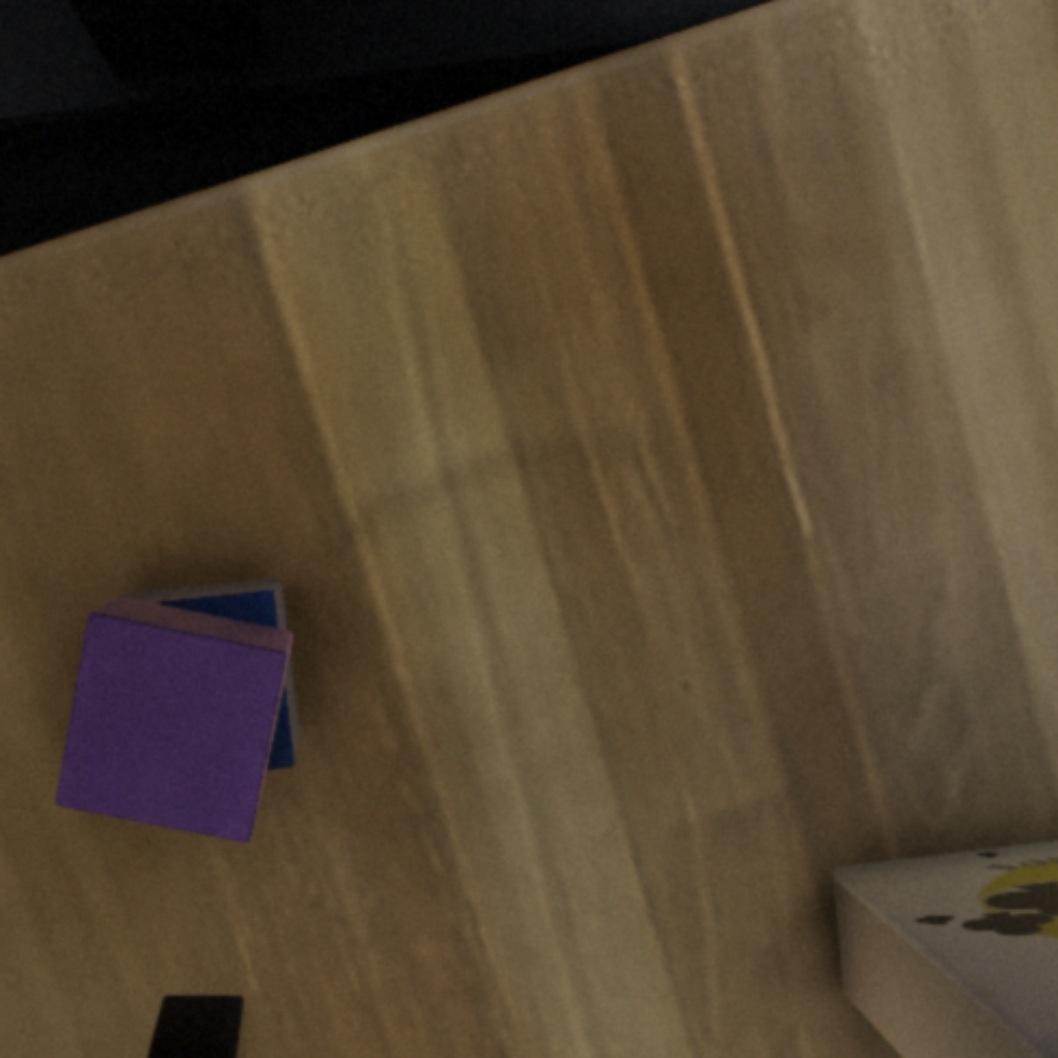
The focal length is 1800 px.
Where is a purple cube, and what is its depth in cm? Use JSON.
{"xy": [143, 742], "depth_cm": 23.0}
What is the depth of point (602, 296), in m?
0.271
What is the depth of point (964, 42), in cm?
26.6
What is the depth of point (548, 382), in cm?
27.3
